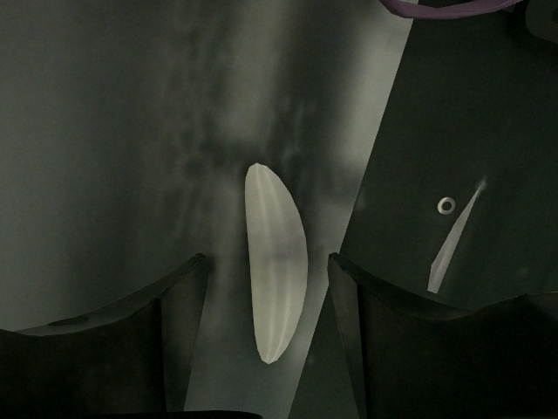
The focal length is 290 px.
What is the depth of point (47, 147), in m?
0.149
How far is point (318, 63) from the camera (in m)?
0.141
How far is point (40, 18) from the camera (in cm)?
13.5
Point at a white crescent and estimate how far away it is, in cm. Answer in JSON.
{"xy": [282, 242], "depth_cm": 15.1}
